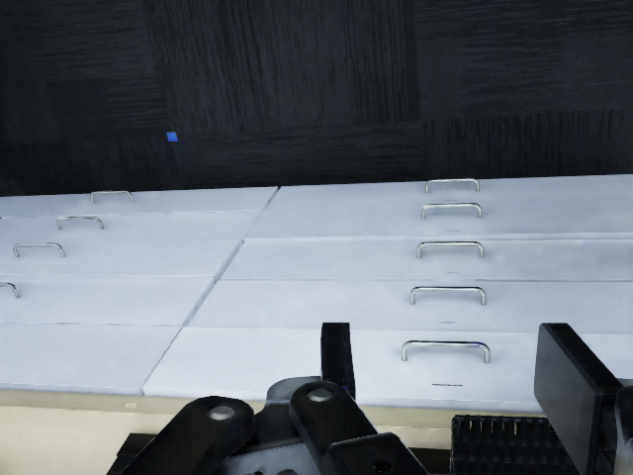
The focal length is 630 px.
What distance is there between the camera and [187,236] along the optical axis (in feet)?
4.08

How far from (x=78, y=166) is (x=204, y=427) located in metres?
1.66

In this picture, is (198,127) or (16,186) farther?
(16,186)

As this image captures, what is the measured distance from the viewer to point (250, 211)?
1.31 metres

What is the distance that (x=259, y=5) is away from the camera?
1364 millimetres

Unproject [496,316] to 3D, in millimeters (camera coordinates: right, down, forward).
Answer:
(248, 109, 869)

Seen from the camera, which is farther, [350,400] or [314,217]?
[314,217]

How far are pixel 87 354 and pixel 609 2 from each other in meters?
1.14

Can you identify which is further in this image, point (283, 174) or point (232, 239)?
point (283, 174)

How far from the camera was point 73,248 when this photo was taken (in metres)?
1.22

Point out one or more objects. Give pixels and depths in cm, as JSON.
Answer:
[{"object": "counter drawer", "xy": [56, 203], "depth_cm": 149.7}]

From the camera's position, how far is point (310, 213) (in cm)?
124.6

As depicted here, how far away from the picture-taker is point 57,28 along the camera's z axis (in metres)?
1.48

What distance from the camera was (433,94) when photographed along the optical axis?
4.513 ft

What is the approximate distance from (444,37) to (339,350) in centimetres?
128.1

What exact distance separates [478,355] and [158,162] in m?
1.06

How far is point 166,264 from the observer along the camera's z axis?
1.11 meters

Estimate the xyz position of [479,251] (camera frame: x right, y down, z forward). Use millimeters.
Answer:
(269, 24, 1041)
